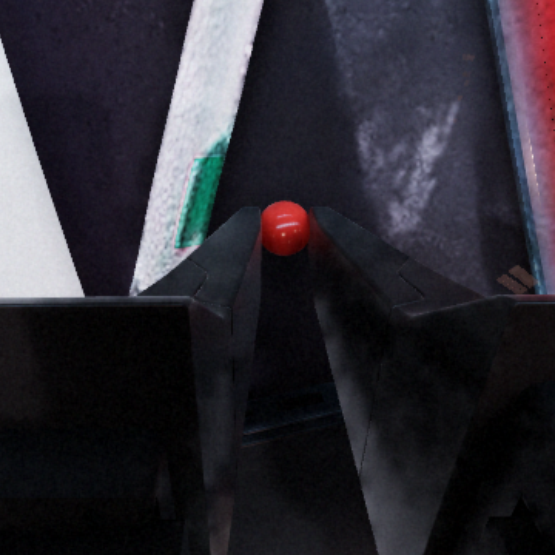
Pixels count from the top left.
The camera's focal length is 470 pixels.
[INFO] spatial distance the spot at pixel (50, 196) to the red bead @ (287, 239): 0.07 m
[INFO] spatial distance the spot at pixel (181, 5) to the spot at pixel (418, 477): 0.11 m
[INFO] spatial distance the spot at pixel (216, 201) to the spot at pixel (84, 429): 0.09 m
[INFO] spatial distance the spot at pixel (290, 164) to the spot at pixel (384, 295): 0.07 m
